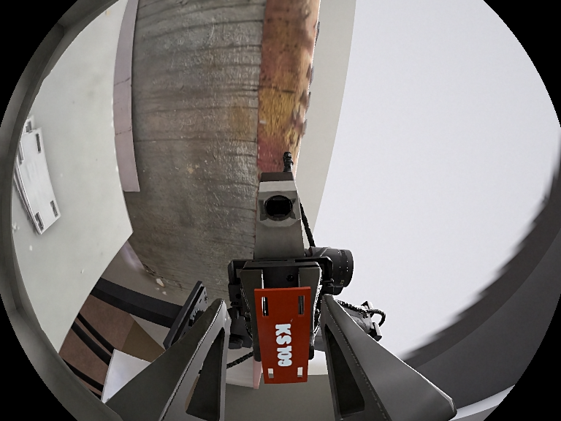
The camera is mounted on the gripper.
the white slotted plate at column 53, row 216 distance from viewpoint ... 87 millimetres
range to the point at column 263, row 261 ... 187 millimetres
d_depth(the point at column 256, row 259, the point at column 318, row 280) ... 43 millimetres
